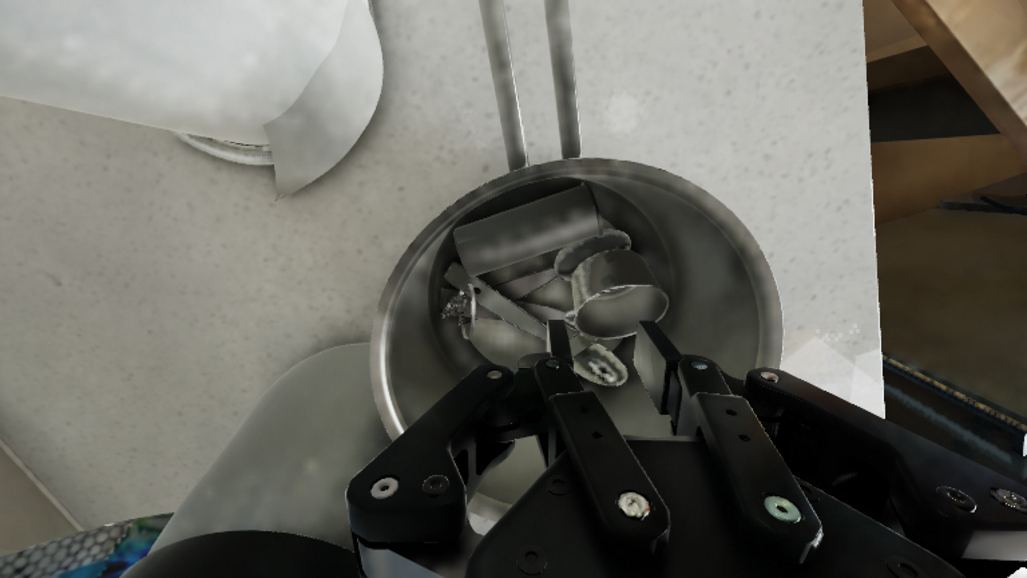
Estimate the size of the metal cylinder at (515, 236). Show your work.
Physical span ≈ 8.1 cm
Edge pixels: (460, 257), (597, 207)
Span in pixels = sqrt((597 - 460)^2 + (257 - 207)^2) = 146 px
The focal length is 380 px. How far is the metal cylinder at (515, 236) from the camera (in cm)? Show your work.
Distance from the camera = focal length * physical span / span in pixels = 380 * 8.1 / 146 = 21.1 cm
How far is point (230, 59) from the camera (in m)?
0.13
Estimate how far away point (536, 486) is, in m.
0.08
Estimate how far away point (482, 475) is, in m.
0.11
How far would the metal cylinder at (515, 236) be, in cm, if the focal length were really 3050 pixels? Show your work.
Distance from the camera = focal length * physical span / span in pixels = 3050 * 8.1 / 146 = 169.2 cm
